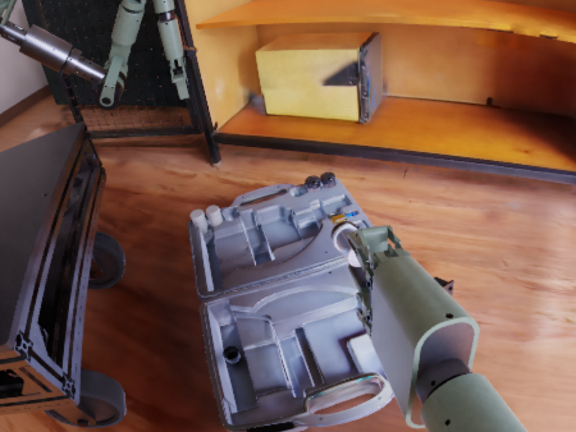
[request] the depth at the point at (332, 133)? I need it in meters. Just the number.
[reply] 1.035
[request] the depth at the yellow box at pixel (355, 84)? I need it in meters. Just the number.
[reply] 0.980
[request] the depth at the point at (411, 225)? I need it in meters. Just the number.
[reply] 0.864
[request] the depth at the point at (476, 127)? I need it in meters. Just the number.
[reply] 0.962
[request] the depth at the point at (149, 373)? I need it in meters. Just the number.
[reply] 0.660
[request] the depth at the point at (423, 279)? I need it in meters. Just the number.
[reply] 0.248
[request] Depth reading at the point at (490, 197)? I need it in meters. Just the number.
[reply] 0.889
